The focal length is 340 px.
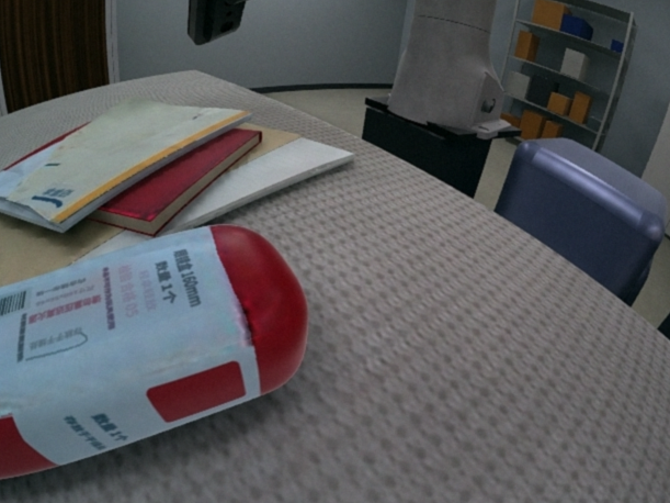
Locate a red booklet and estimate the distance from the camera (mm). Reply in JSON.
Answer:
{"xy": [138, 203], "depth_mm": 158}

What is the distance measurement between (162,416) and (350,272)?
0.112 m

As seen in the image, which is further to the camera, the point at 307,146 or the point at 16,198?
the point at 307,146

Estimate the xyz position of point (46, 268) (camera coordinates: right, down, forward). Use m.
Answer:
(-0.145, 0.009, 0.126)

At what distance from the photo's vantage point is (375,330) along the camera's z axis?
0.140m

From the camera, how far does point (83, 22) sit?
2.463 feet

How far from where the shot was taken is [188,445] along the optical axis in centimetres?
9.0

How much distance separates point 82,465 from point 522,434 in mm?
158

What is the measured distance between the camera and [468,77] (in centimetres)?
36.0

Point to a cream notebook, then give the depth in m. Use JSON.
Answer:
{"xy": [156, 126], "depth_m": 0.235}

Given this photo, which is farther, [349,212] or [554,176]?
[554,176]

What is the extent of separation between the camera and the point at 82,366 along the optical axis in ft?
0.199

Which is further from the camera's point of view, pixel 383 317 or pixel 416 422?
pixel 383 317

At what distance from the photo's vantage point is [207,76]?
0.602 meters

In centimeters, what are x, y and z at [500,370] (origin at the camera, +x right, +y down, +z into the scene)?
(7.0, 5.1, 12.6)

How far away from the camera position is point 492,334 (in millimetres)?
142

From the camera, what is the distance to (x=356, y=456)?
0.095 meters

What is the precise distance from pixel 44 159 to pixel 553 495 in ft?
1.166

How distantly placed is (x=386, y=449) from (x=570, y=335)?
11.8 cm
